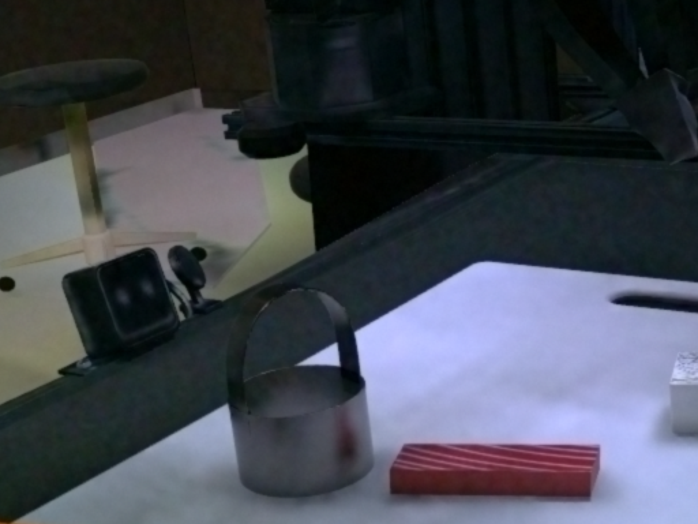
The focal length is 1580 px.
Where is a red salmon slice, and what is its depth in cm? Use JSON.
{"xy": [473, 461], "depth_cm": 59.8}
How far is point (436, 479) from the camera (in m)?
0.595
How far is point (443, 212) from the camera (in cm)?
100.8
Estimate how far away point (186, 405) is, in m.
0.731
